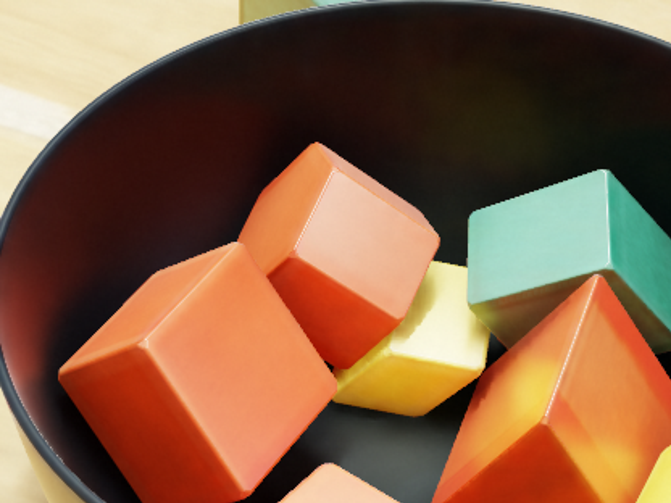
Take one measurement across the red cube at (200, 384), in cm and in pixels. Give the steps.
True span ≈ 4.5 cm
Edge pixels: (106, 449), (295, 320)
Apparent span = √((295 − 106)² + (449 − 320)²) = 229 px
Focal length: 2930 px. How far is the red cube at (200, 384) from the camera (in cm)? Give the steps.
Distance = focal length × true span / apparent span = 2930 × 4.5 / 229 = 57.6 cm
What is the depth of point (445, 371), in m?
0.592
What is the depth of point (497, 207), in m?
0.597
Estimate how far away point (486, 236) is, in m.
0.594
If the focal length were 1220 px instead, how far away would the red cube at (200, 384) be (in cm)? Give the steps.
Distance = focal length × true span / apparent span = 1220 × 4.5 / 229 = 24.0 cm
